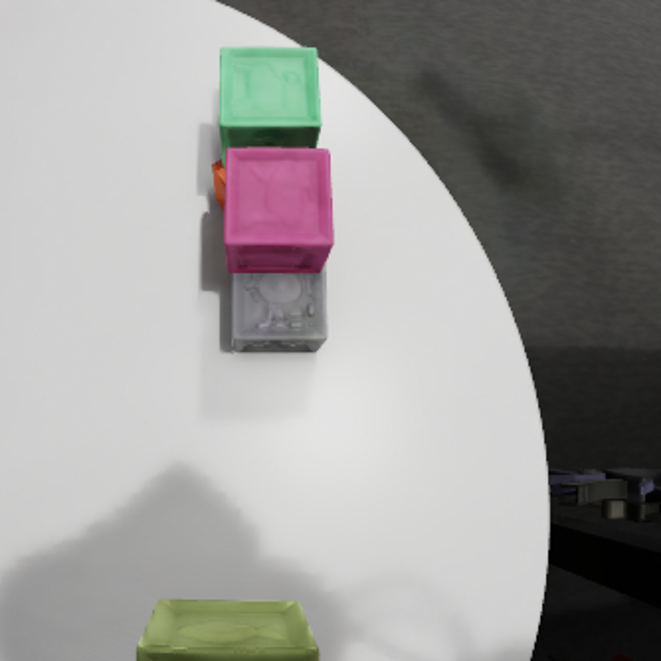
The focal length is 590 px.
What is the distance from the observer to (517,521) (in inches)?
15.30

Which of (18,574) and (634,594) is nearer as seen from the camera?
(18,574)

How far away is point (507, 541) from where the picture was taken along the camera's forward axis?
0.385 meters

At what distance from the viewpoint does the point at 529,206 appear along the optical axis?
1279 millimetres

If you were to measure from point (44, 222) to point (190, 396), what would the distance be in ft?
0.537

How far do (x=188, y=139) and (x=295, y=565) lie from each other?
11.96 inches

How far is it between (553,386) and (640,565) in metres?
0.679

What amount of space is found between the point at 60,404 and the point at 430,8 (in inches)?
54.83

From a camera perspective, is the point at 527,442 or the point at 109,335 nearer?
the point at 109,335

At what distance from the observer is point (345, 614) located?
36.1 cm

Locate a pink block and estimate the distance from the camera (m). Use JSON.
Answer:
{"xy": [280, 185], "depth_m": 0.292}

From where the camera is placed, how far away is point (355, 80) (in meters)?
1.274

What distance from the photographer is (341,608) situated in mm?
361

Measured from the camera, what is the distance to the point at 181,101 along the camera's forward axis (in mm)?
406

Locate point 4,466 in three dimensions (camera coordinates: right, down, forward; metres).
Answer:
(-0.217, 0.088, 0.344)

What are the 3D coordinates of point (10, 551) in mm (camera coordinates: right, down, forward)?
(-213, 146, 335)

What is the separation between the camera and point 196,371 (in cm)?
37.4

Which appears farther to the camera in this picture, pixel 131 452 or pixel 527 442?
pixel 527 442

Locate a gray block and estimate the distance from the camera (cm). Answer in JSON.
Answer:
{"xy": [266, 299], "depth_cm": 33.7}
